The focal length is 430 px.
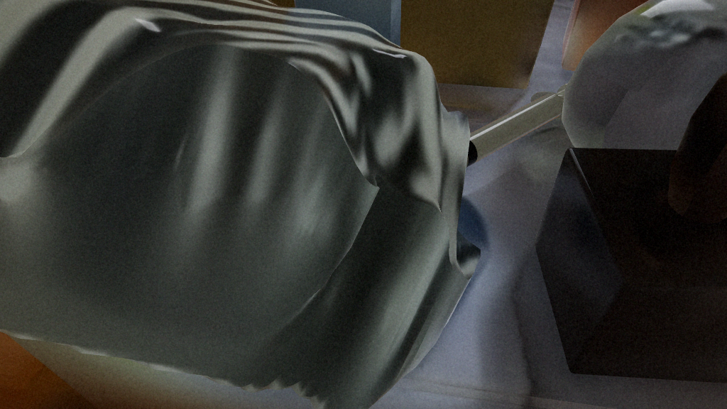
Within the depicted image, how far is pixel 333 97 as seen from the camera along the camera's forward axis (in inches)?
3.39

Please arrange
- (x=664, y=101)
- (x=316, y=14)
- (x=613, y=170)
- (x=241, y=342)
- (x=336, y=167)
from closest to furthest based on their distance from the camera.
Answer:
1. (x=336, y=167)
2. (x=241, y=342)
3. (x=316, y=14)
4. (x=613, y=170)
5. (x=664, y=101)

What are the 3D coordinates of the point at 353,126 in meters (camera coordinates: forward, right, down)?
(0.099, -0.002, -0.018)

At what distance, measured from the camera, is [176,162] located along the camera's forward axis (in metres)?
0.09

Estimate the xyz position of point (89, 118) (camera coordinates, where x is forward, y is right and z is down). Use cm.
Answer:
(8.0, -5.1, -1.6)

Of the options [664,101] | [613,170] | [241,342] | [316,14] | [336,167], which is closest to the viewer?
[336,167]

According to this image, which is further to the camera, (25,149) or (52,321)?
(52,321)

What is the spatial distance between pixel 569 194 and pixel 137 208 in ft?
0.47

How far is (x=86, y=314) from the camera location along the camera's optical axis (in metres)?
0.11

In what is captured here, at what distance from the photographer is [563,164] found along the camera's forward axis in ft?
0.55

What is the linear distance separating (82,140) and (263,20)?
0.05 metres

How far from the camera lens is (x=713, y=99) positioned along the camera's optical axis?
0.12 m

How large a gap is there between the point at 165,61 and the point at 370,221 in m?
0.06

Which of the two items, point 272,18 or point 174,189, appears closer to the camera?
point 174,189

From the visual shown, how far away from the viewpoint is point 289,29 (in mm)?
103

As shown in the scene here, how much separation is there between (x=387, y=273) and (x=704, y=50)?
0.568ft

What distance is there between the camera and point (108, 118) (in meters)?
0.08

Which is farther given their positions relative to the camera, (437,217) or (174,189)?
(437,217)

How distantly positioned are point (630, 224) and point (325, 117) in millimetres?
109

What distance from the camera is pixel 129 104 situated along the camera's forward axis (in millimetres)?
81

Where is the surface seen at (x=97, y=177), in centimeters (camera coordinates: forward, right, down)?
(8.6, -5.3, -0.5)

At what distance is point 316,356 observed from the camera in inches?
4.88

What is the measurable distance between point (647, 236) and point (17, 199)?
0.537 ft
